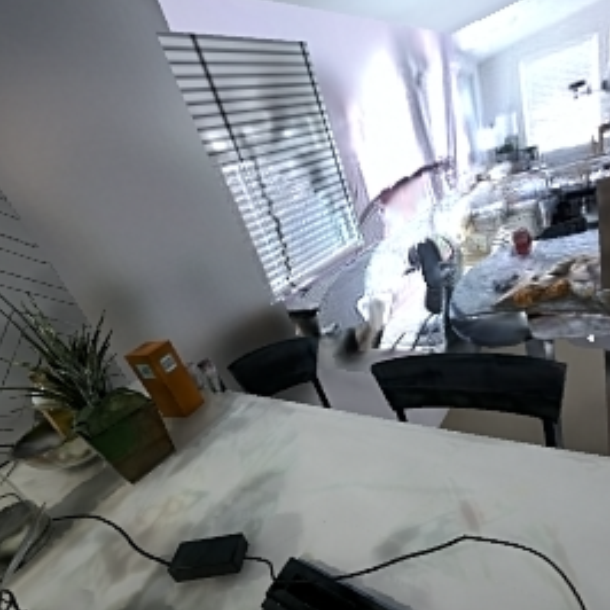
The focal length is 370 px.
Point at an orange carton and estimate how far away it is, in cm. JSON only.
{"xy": [175, 400], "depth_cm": 100.0}
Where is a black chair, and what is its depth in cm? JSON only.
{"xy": [464, 388], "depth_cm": 86.4}
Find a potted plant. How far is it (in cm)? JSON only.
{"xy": [136, 441], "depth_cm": 81.5}
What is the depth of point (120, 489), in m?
0.826
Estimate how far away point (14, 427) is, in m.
1.131
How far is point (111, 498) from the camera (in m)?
0.807
